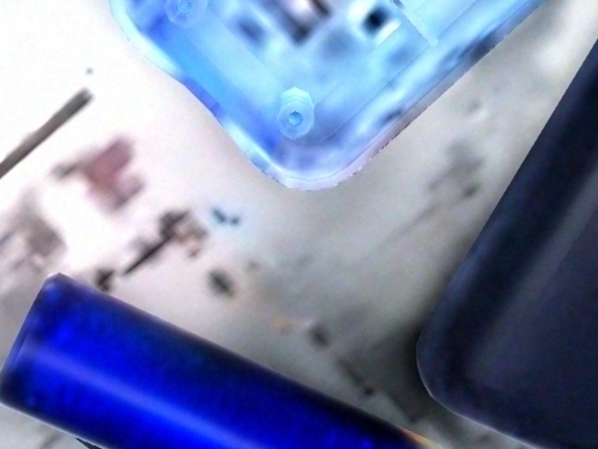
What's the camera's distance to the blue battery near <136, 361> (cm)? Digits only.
13.6
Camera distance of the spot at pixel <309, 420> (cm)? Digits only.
14.3
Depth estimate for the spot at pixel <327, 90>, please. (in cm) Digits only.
14.0
